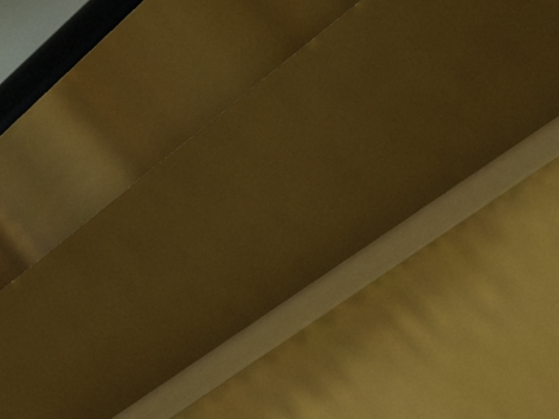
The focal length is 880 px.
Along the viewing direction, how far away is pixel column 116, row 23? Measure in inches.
8.5
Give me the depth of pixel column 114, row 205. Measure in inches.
7.7
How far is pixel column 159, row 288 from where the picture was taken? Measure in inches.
7.7
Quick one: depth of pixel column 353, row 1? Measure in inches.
7.8
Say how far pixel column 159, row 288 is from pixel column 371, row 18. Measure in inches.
2.9
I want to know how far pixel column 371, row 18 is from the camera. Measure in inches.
7.4
